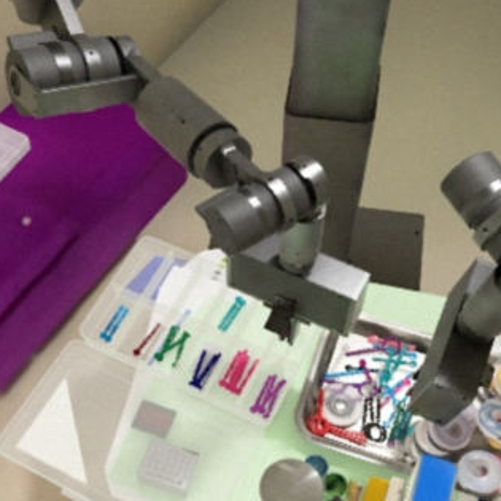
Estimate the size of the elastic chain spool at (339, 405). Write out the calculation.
Real span ~ 5.4 cm
Edge pixels: (323, 405), (363, 407)
Span in the image = sqrt((363 - 323)**2 + (407 - 405)**2) = 40 px
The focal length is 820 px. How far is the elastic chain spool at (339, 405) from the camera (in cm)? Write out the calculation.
Distance from the camera = focal length * real span / span in the image = 820 * 5.4 / 40 = 110.7 cm
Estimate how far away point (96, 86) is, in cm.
94.3
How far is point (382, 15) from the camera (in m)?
1.179
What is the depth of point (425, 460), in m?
0.955
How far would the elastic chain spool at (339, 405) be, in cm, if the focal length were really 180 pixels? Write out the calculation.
Distance from the camera = focal length * real span / span in the image = 180 * 5.4 / 40 = 24.3 cm
